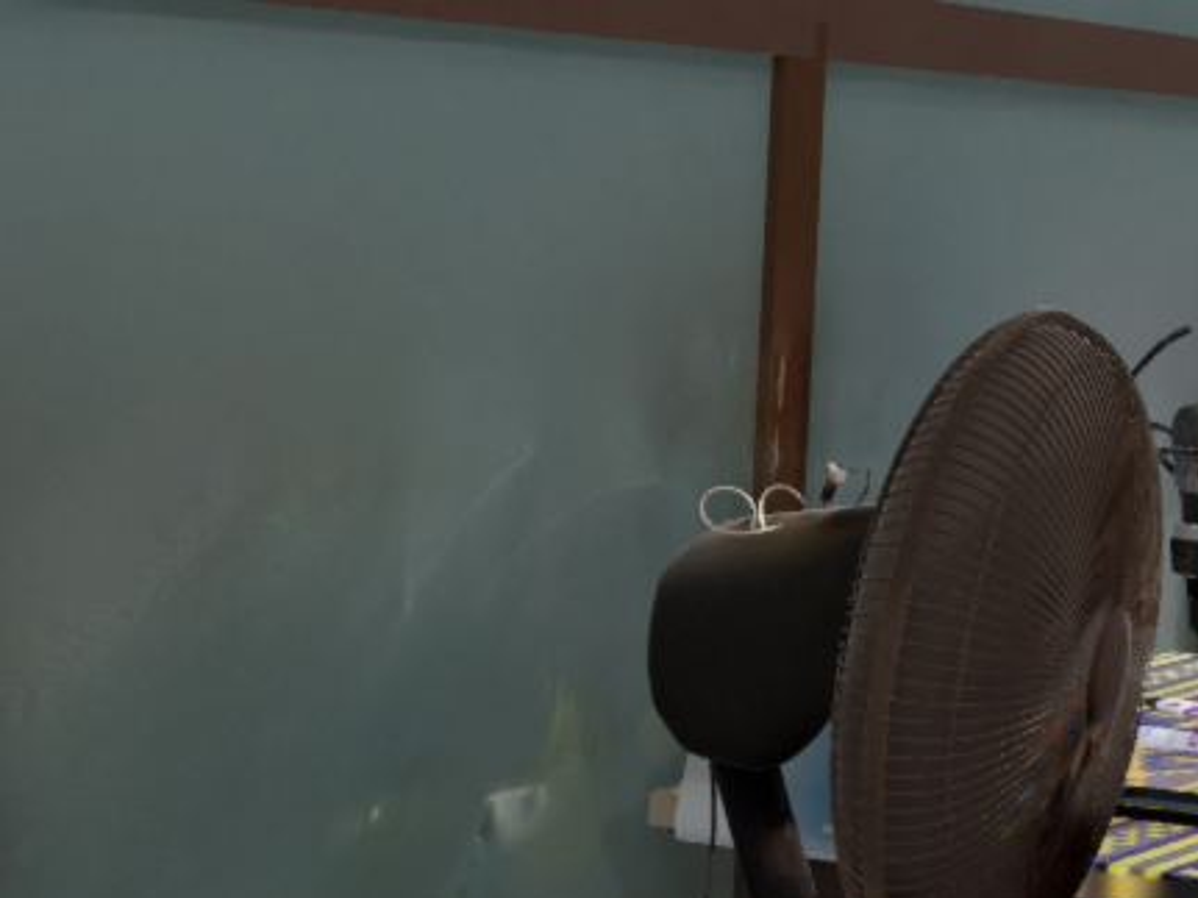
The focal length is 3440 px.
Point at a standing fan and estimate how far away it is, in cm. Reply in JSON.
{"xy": [1018, 707], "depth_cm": 205.2}
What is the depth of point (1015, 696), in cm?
204.7
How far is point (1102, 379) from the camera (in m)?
2.163
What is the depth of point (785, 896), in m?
2.241
